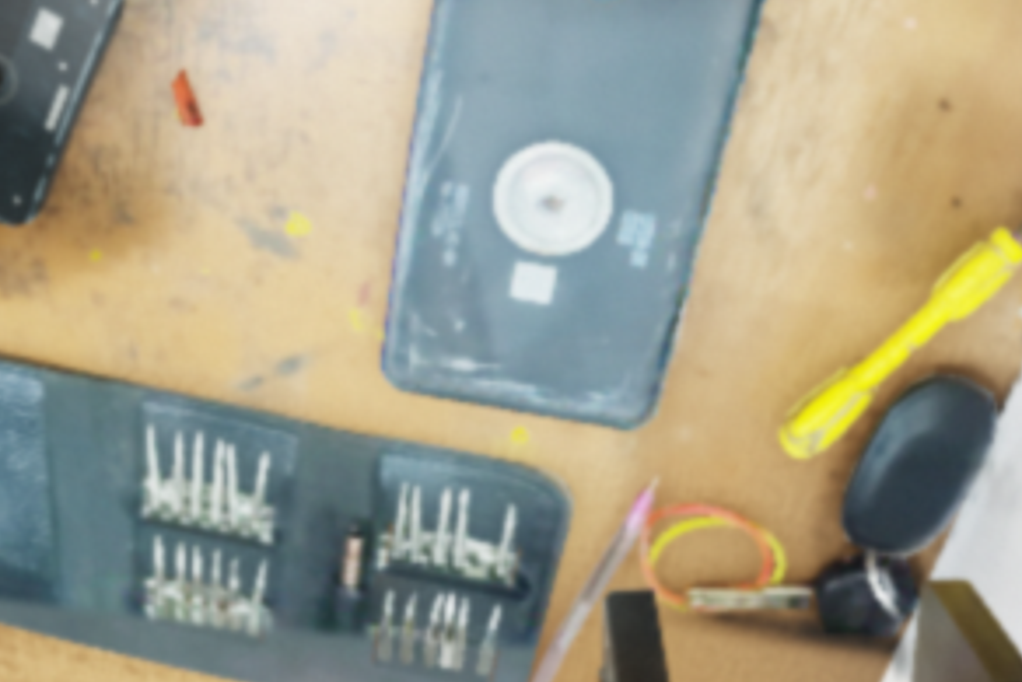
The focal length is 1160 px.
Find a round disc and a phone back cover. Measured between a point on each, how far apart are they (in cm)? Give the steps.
Round disc: at (533, 180), depth ≈ 29.0 cm
Phone back cover: at (533, 330), depth ≈ 31.7 cm
Offset in the image plane ≈ 3.7 cm
Depth offset = 31.7 - 29.0 = 2.7 cm
Distance = √(offset in the image plane² + depth offset²) = √(3.7² + 2.7²) = 4.6 cm
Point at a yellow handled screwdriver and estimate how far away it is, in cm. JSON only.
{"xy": [838, 407], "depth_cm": 32.0}
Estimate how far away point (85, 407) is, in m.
0.317
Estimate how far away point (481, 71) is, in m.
0.279
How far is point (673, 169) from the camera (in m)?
0.295
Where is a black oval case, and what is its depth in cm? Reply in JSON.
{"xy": [904, 463], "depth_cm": 32.7}
